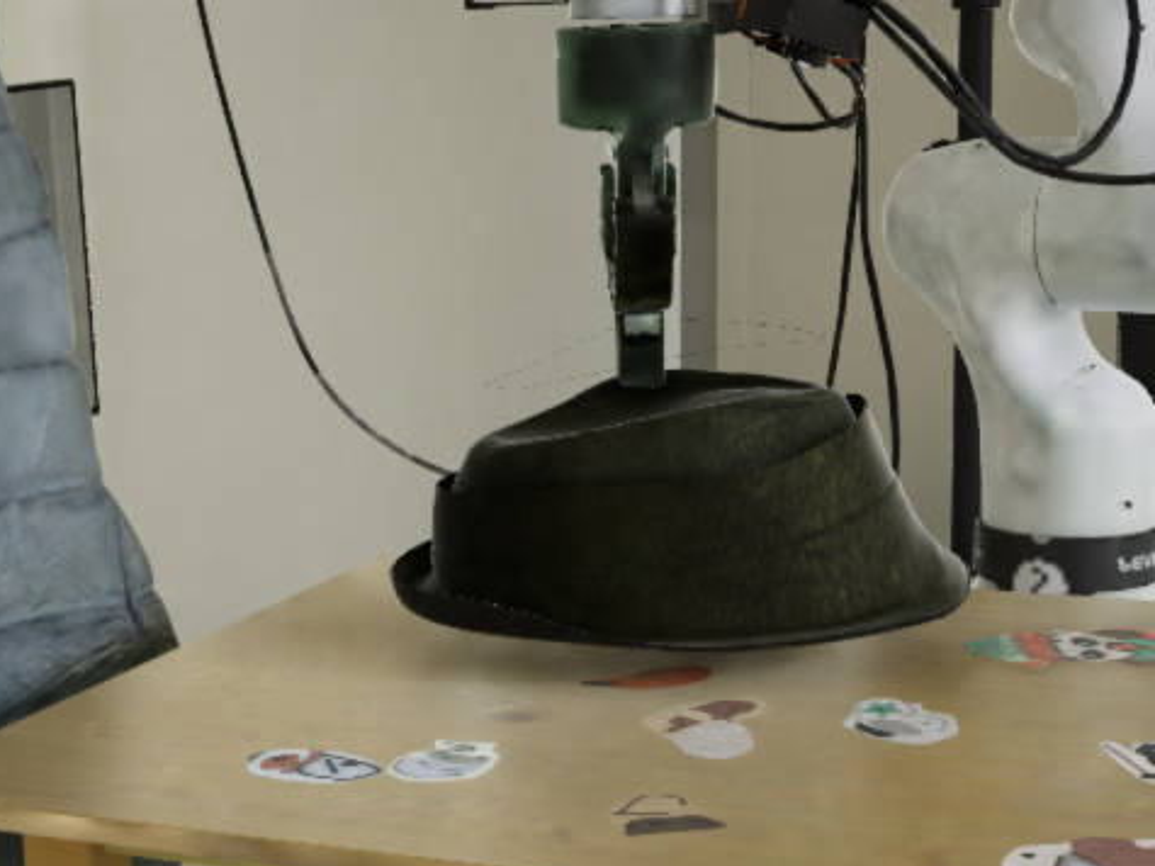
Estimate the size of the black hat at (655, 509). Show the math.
Physical span ≈ 22.2 cm
Edge pixels: (433, 509), (911, 509)
Span in pixels = 911 - 433 = 478 px
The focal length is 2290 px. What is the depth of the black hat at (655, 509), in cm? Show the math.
Distance from the camera = focal length · physical span / span in pixels = 2290 · 22.2 / 478 = 106.4 cm
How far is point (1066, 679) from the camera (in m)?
1.014
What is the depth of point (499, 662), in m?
1.072
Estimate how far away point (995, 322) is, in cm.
145.8
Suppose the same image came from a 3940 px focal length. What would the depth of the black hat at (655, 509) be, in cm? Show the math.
Distance from the camera = focal length · physical span / span in pixels = 3940 · 22.2 / 478 = 183.0 cm
